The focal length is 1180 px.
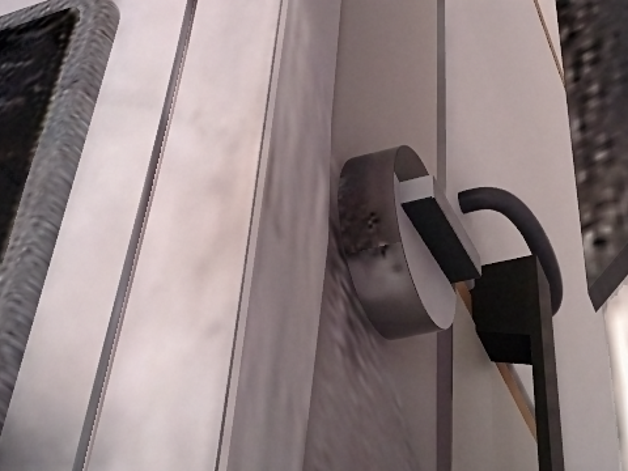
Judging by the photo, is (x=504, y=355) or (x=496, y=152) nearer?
(x=504, y=355)

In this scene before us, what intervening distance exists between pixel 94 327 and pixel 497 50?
1.076 ft

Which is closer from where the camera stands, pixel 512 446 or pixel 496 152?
pixel 512 446

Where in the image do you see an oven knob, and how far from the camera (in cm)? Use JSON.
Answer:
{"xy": [421, 249], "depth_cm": 25.6}

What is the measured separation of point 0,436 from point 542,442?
0.541 feet

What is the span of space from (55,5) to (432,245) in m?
0.101

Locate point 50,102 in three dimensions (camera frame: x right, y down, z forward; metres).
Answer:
(-0.054, -0.027, 0.243)

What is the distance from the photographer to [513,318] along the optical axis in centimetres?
34.1

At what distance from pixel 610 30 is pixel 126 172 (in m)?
0.131

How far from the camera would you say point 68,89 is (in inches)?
9.55

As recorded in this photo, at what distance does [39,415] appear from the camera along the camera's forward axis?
0.189m

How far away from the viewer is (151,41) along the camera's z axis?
9.86 inches

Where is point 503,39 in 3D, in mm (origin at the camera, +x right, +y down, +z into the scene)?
(81, -84, 510)

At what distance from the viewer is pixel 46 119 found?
0.239 metres

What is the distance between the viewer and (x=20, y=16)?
0.273 m

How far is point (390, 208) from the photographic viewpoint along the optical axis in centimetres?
24.5

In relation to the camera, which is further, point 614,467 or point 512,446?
point 614,467

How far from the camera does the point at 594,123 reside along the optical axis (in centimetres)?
10.2
